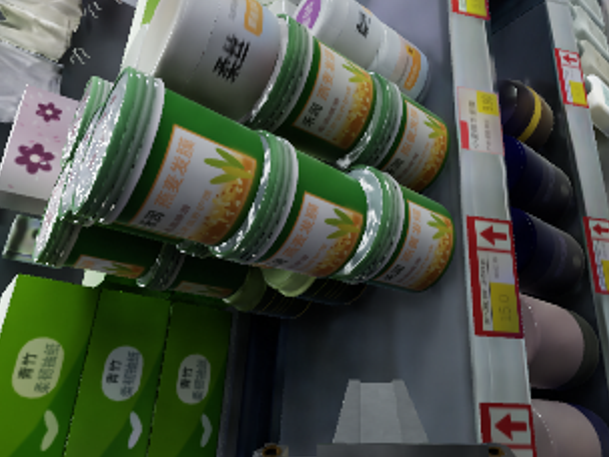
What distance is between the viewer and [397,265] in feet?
1.266

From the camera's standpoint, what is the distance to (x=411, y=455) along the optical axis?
75 mm

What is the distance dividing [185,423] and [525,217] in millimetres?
470

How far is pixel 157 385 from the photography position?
1.946 ft

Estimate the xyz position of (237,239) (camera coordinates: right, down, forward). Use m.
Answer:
(-0.045, 0.008, 0.339)

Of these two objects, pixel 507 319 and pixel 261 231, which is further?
pixel 507 319

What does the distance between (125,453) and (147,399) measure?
5.8 centimetres

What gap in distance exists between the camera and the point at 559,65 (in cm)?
71.1

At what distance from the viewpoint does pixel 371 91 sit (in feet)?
1.332

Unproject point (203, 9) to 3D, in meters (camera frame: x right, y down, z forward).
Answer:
(-0.065, -0.144, 0.329)

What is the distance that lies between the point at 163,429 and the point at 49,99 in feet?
1.895

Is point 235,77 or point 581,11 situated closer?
point 235,77

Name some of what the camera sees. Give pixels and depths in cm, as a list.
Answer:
- green tub [319, 211]: 34.7 cm
- green tissue box [53, 315]: 55.6 cm

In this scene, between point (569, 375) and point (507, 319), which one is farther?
point (569, 375)

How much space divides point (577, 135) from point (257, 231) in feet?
1.844

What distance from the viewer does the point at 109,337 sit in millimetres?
581

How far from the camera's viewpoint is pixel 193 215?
0.315 m

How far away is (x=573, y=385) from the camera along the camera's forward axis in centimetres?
54.9
